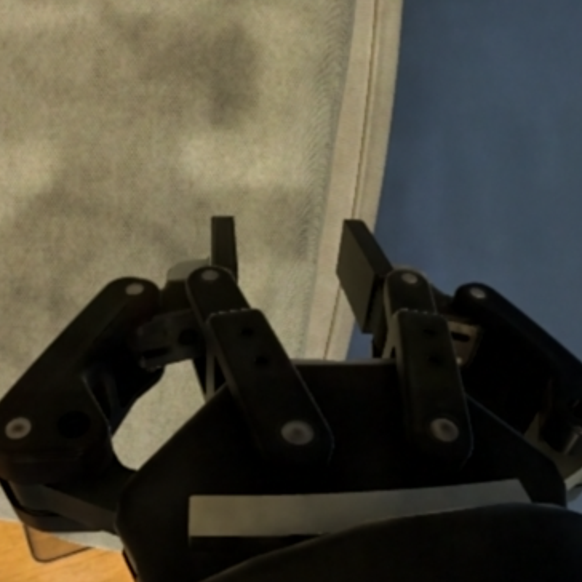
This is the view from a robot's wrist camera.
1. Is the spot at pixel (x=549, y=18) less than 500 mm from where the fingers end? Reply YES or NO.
YES
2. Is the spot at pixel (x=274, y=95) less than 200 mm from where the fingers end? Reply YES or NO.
YES
